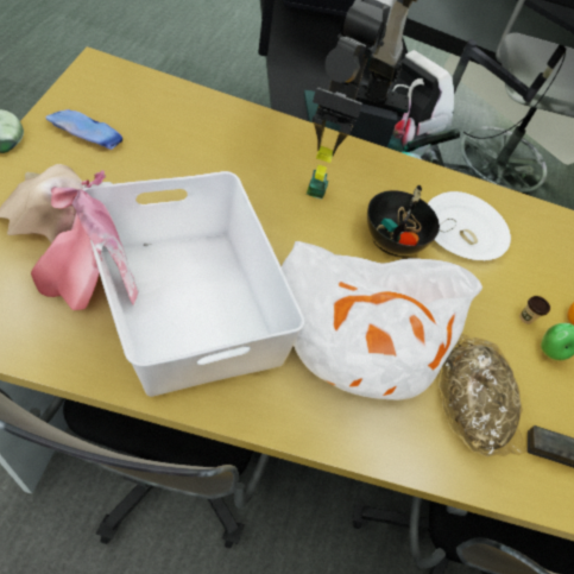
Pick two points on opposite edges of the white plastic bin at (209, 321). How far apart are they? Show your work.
True size ≈ 39.1 cm
Opposite edges: (168, 178), (225, 379)
Size in the image = √((225 − 168)² + (379 − 178)²) = 209 px
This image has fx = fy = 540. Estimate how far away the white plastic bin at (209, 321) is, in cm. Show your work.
Depth = focal length × true size ÷ size in the image = 540 × 39.1 ÷ 209 = 101.0 cm
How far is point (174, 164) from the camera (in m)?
1.228
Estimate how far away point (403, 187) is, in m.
1.370
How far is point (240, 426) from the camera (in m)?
0.946
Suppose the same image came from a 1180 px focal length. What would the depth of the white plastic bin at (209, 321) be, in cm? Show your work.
Depth = focal length × true size ÷ size in the image = 1180 × 39.1 ÷ 209 = 220.8 cm
